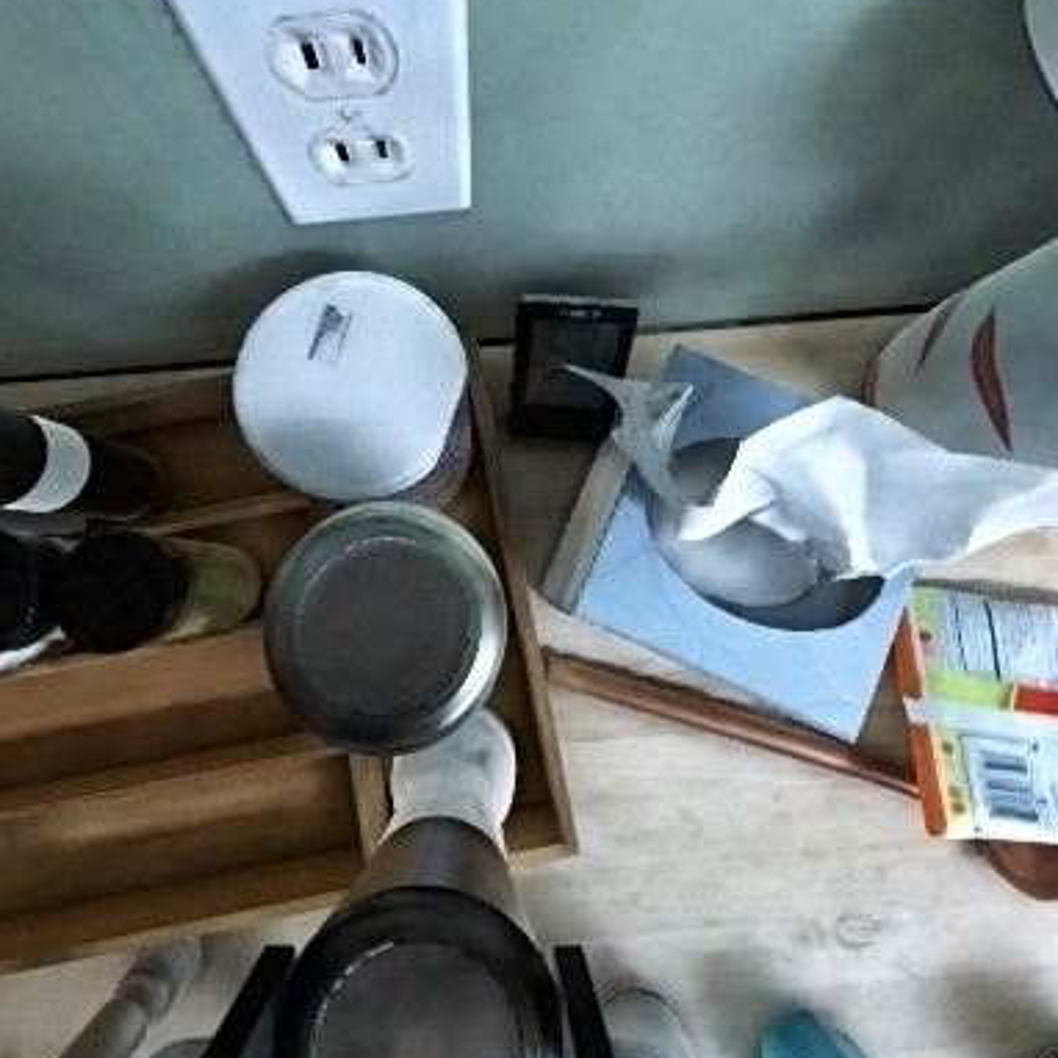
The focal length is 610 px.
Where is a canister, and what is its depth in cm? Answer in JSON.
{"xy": [389, 422], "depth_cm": 21.8}
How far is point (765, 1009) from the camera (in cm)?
32.4
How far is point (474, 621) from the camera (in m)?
0.16
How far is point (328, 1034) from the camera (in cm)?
13.0
